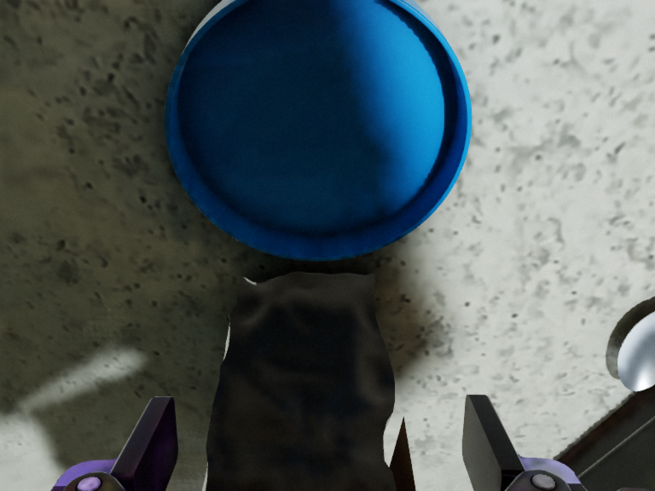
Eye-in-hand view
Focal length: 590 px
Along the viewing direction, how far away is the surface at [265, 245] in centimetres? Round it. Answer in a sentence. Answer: I'd say 21 centimetres.
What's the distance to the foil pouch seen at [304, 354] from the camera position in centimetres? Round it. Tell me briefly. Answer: Maybe 20 centimetres.
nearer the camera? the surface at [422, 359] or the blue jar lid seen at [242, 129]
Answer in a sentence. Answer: It looks like the blue jar lid seen at [242, 129] is nearer.
